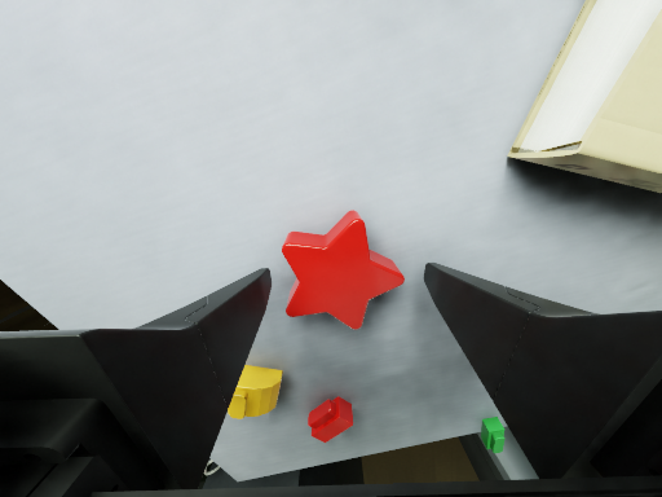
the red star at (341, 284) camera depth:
10.1 cm
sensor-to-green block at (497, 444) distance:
16.9 cm
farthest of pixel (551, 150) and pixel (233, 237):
pixel (233, 237)
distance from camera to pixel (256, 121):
9.0 cm
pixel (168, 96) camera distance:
8.6 cm
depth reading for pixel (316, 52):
8.1 cm
